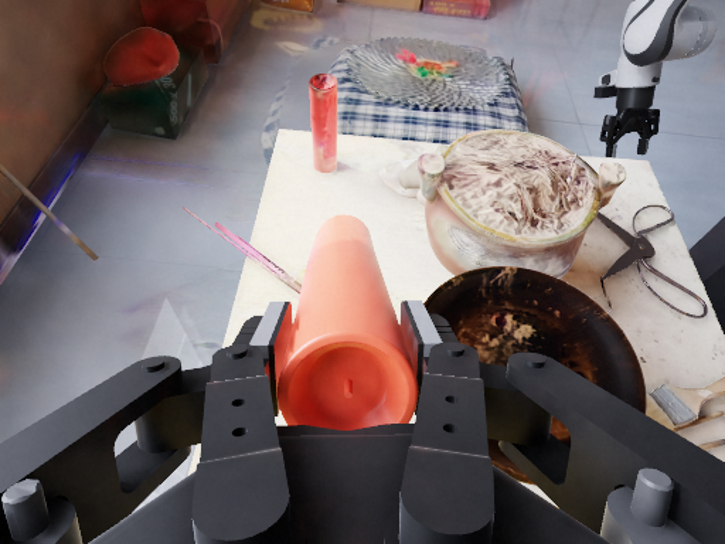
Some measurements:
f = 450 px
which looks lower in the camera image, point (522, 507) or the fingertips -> Point (522, 507).
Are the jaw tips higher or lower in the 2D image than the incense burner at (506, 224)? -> Lower.
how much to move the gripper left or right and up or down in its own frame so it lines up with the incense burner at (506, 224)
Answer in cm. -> Right 16 centimetres, then down 2 centimetres.
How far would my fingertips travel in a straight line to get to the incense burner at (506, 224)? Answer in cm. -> Approx. 34 centimetres.
